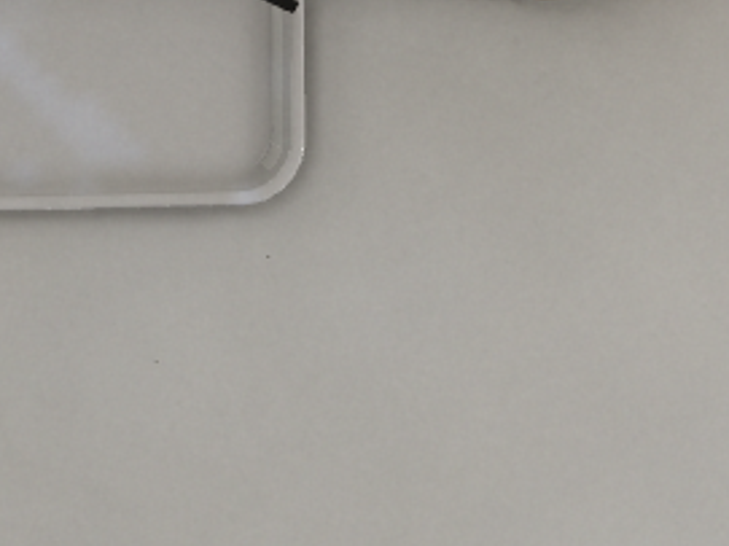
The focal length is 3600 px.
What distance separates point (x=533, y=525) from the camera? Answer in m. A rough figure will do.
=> 1.7 meters from the camera.
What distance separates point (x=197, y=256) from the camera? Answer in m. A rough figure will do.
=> About 1.7 meters.
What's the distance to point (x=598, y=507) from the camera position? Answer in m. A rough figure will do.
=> Its depth is about 1.7 meters.
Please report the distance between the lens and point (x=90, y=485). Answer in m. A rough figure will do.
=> Point (x=90, y=485) sits about 1.7 meters away.
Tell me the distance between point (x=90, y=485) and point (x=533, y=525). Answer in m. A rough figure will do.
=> Around 0.2 meters, point to point.
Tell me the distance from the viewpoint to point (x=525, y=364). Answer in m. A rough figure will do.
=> About 1.7 meters.
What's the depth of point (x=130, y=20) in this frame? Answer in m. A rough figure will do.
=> 1.7 meters.
